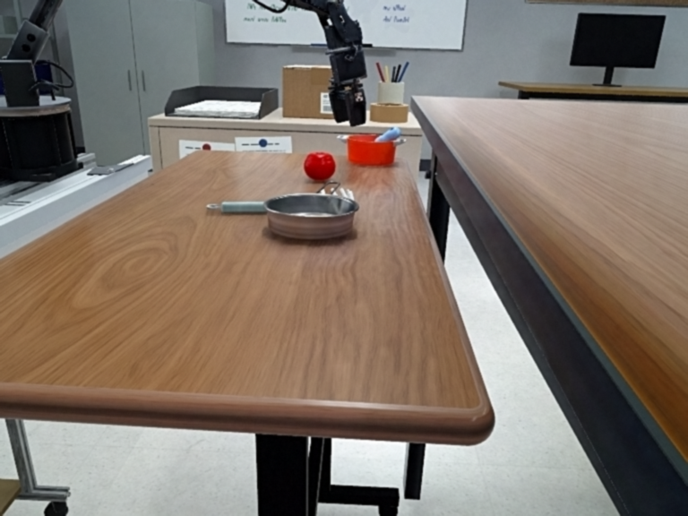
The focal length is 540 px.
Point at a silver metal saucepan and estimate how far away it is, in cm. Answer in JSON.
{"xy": [317, 225], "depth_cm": 51.6}
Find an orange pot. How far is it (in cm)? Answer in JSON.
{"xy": [367, 153], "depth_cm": 88.4}
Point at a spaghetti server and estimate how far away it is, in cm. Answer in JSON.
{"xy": [228, 209], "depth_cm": 60.4}
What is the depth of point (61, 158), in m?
0.652
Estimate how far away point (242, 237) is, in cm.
53.1
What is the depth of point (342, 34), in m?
0.762
